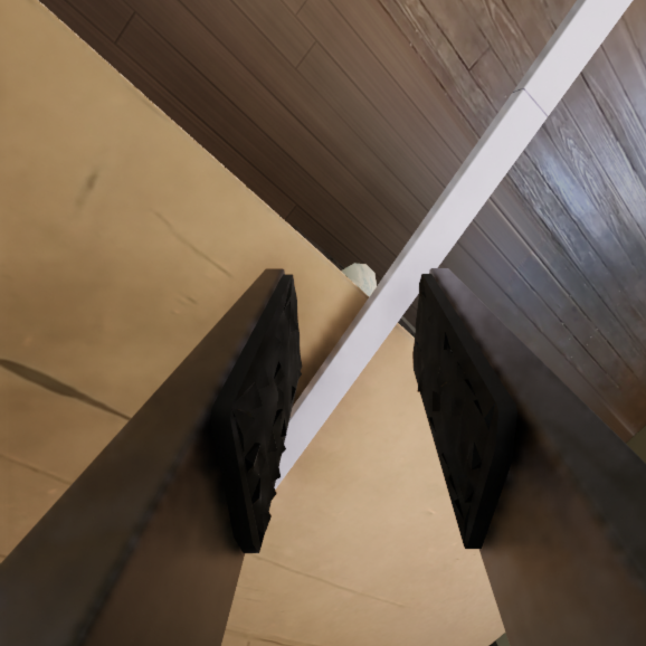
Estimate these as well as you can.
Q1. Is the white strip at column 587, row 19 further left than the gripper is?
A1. No.

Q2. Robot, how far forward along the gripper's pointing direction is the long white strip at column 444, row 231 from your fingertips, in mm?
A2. Approx. 27 millimeters.

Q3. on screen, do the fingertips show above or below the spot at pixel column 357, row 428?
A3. Above.

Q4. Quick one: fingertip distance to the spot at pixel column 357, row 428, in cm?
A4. Approx. 5.6 centimeters.

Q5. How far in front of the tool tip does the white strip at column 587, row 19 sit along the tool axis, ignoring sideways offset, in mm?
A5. Approx. 38 millimeters.

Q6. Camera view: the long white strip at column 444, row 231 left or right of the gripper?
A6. Right.

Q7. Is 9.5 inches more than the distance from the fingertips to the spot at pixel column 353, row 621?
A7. Yes.

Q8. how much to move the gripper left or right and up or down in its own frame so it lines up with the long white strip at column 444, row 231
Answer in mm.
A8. 25 millimeters to the right, 15 millimeters up.

